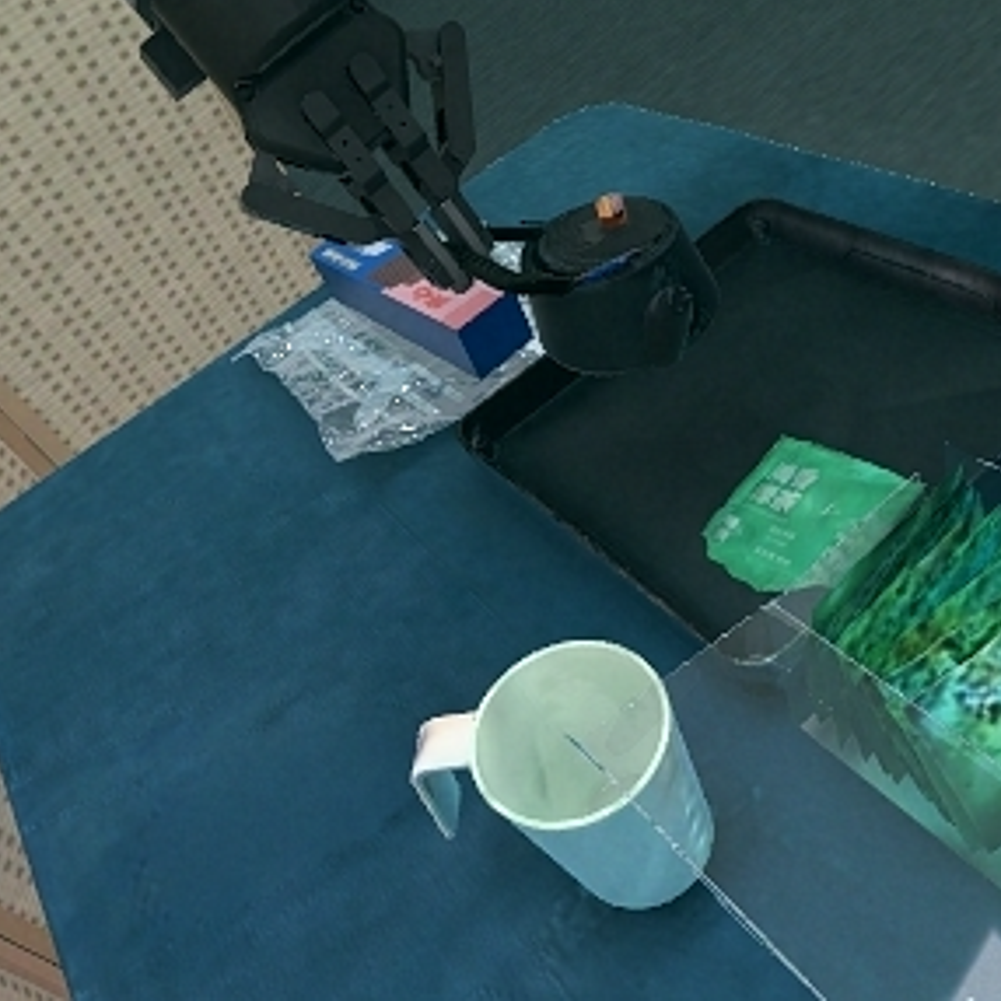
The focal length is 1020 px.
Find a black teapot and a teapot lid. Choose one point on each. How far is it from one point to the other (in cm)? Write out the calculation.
Black teapot: pixel (673, 299), depth ~ 45.9 cm
Teapot lid: pixel (600, 222), depth ~ 49.6 cm
Offset across the image ~ 5.4 cm
Depth offset = 49.6 - 45.9 = 3.7 cm
Straight-line distance = sqrt(offset across the image**2 + depth offset**2) = sqrt(5.4**2 + 3.7**2) = 6.5 cm
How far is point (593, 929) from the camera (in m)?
0.432
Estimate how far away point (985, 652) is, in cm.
37.4
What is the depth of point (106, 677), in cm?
64.4
